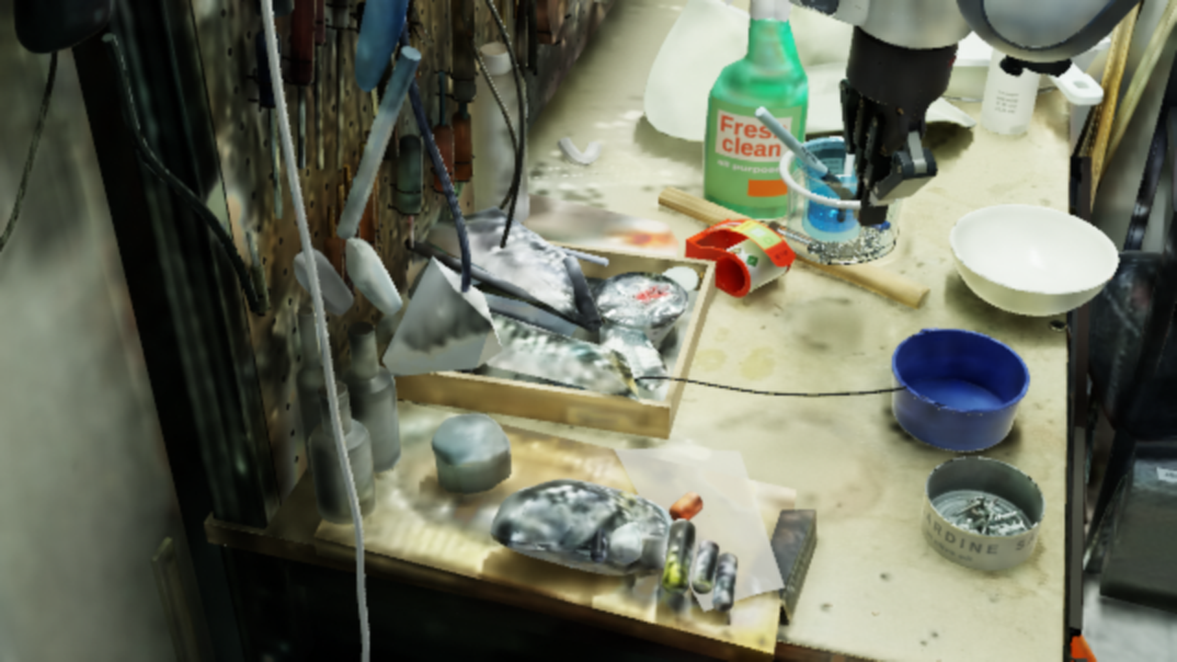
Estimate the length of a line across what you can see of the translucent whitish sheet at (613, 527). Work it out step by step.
True size ≈ 19.5 cm
Edge pixels: (491, 524), (766, 532)
Size in the image = √((766 − 491)² + (532 − 524)²) = 275 px
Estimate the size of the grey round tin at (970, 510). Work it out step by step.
True size ≈ 8.0 cm
Edge pixels: (923, 499), (1038, 528)
Size in the image = √((1038 − 923)² + (528 − 499)²) = 119 px
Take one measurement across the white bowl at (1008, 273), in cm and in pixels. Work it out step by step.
True size ≈ 14.1 cm
Edge pixels: (950, 250), (1114, 270)
Size in the image = √((1114 − 950)² + (270 − 250)²) = 165 px
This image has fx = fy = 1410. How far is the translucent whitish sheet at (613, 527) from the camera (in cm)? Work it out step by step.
Distance from the camera = focal length × true size ÷ size in the image = 1410 × 19.5 ÷ 275 = 100.0 cm
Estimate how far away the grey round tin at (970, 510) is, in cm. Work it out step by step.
Distance from the camera = focal length × true size ÷ size in the image = 1410 × 8.0 ÷ 119 = 94.8 cm
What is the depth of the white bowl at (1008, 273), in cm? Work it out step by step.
Distance from the camera = focal length × true size ÷ size in the image = 1410 × 14.1 ÷ 165 = 120.5 cm
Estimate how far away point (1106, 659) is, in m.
2.122
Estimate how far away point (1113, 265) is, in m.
1.215
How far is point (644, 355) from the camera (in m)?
1.141
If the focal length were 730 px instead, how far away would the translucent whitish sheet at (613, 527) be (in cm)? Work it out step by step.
Distance from the camera = focal length × true size ÷ size in the image = 730 × 19.5 ÷ 275 = 51.8 cm
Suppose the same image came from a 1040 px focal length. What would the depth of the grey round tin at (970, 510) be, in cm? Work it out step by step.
Distance from the camera = focal length × true size ÷ size in the image = 1040 × 8.0 ÷ 119 = 69.9 cm
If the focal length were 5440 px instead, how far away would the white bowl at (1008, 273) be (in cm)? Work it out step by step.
Distance from the camera = focal length × true size ÷ size in the image = 5440 × 14.1 ÷ 165 = 464.9 cm
